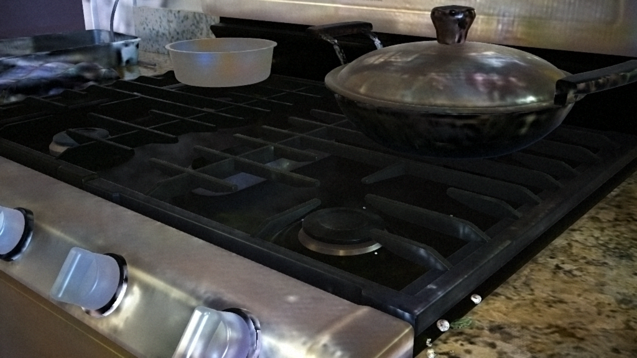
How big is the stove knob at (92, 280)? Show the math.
Real size ≈ 4.2 cm
Edges: (60, 271), (116, 287)
Size in pixels = √((116 - 60)² + (287 - 271)²) = 58 px
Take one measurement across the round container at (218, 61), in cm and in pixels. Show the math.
Real size ≈ 14.9 cm
Edges: (171, 62), (271, 62)
Size in pixels = 271 - 171 = 100 px
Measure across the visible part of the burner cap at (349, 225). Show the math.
Real size ≈ 7.5 cm
Edges: (302, 225), (385, 225)
Size in pixels = 385 - 302 = 83 px
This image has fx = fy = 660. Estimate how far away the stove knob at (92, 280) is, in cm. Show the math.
Depth = focal length · real size / size in pixels = 660 · 4.2 / 58 = 47.8 cm
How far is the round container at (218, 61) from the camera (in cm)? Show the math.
Depth = focal length · real size / size in pixels = 660 · 14.9 / 100 = 98.3 cm
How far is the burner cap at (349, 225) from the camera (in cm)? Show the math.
Depth = focal length · real size / size in pixels = 660 · 7.5 / 83 = 59.6 cm
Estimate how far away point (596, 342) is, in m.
0.420
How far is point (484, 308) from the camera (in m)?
0.460
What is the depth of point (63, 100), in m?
0.984
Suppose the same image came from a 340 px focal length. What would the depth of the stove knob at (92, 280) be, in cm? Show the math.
Depth = focal length · real size / size in pixels = 340 · 4.2 / 58 = 24.6 cm
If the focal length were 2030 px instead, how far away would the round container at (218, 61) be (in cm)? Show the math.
Depth = focal length · real size / size in pixels = 2030 · 14.9 / 100 = 302.5 cm
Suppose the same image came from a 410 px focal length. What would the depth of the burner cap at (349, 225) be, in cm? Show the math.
Depth = focal length · real size / size in pixels = 410 · 7.5 / 83 = 37.0 cm
